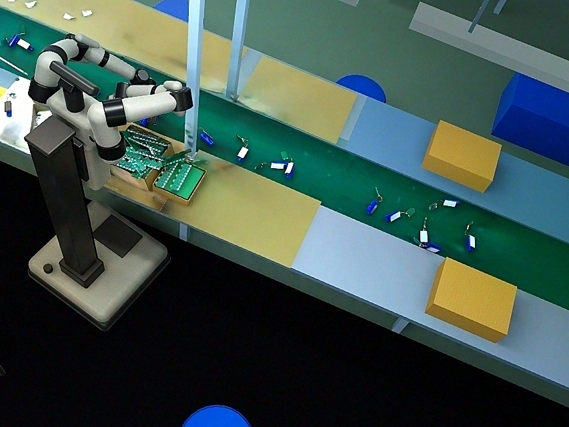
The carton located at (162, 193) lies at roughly 8.5 feet from the camera.
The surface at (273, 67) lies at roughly 10.0 feet from the camera.
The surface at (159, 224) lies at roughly 11.1 feet from the camera.
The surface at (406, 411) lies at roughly 10.1 feet from the camera.
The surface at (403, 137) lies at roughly 9.7 feet from the camera.
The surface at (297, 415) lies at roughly 9.8 feet from the camera.
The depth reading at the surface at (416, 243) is 8.8 feet.
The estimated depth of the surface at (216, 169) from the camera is 8.9 feet.
